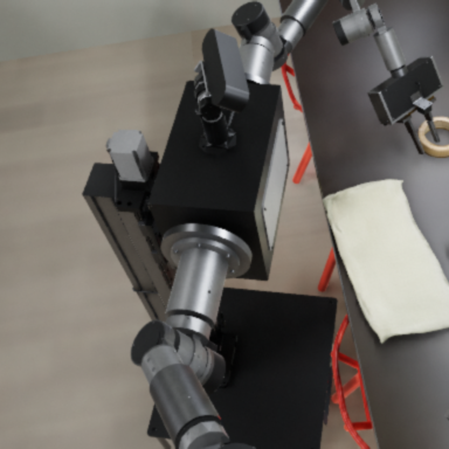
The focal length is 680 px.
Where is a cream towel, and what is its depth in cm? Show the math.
Pixel: (420, 292)
Opposite edges: (350, 281), (427, 243)
Apparent size = sqrt((427 - 350)**2 + (281 - 243)**2) = 86 px
Real size ~ 18.2 cm
Distance from the camera = focal length * real size / apparent size = 680 * 18.2 / 86 = 143.9 cm
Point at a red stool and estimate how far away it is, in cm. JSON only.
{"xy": [357, 426], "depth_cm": 144.1}
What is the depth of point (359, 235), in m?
1.43
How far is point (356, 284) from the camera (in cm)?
136.5
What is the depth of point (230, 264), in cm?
114.5
